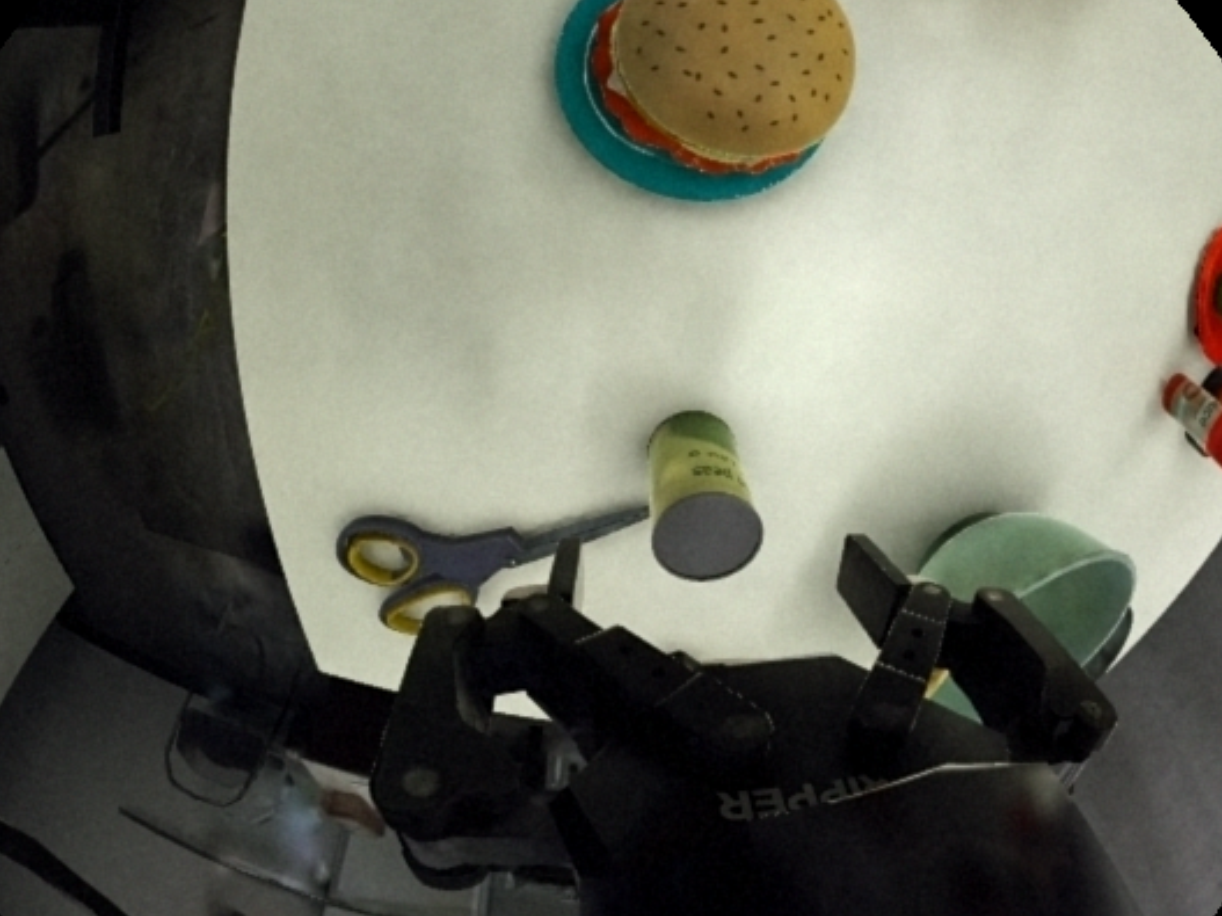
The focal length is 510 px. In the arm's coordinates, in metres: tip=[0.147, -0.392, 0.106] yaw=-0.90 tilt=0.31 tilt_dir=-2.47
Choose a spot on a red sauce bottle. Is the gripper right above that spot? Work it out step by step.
Red sauce bottle: at (1183, 402)
Spot straight below the gripper: (705, 523)
Error right in the image ~ 0.337 m
Error up in the image ~ 0.053 m
Image right, in the arm's axes = (cos(yaw), sin(yaw)) = (cos(-0.90), sin(-0.90)) = (0.622, -0.783)
Image up, in the arm's axes = (-sin(yaw), cos(yaw)) = (0.783, 0.622)
Move = error right * image right + error up * image up = 0.337 * (0.622, -0.783) + 0.053 * (0.783, 0.622) = (0.251, -0.231) m
Goal = tip + move = (0.147, -0.392) + (0.251, -0.231) = (0.398, -0.623) m
Distance to move = sqrt(0.251**2 + (-0.231)**2) = 0.341 m
Lined up (within 0.02 m)? 0.341 >= 0.02, so no
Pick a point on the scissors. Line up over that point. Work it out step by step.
Scissors: at (478, 550)
Spot straight below the gripper: (705, 523)
Error right in the image ~ -0.106 m
Error up in the image ~ -0.064 m
Image right, in the arm's axes = (cos(yaw), sin(yaw)) = (cos(-0.90), sin(-0.90)) = (0.622, -0.783)
Image up, in the arm's axes = (-sin(yaw), cos(yaw)) = (0.783, 0.622)
Move = error right * image right + error up * image up = -0.106 * (0.622, -0.783) + (-0.064) * (0.783, 0.622) = (-0.116, 0.043) m
Goal = tip + move = (0.147, -0.392) + (-0.116, 0.043) = (0.031, -0.349) m
Distance to move = sqrt((-0.116)**2 + 0.043**2) = 0.124 m
Lined up before the move (within 0.02 m)? 0.124 >= 0.02, so no
